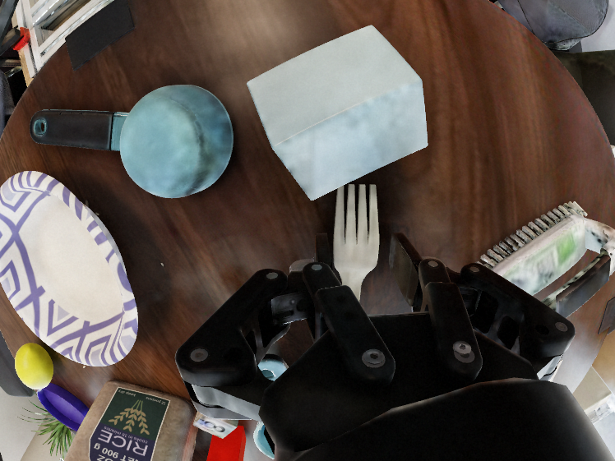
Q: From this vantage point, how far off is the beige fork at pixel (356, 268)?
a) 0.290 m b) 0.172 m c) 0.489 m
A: b
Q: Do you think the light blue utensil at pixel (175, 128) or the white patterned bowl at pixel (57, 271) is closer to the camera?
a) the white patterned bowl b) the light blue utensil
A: b
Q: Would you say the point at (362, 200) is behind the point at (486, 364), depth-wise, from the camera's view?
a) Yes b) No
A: a
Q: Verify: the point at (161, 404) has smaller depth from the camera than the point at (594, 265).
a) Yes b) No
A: b
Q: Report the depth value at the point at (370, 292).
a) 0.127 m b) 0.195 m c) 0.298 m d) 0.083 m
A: b
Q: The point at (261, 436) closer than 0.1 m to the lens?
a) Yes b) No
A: b
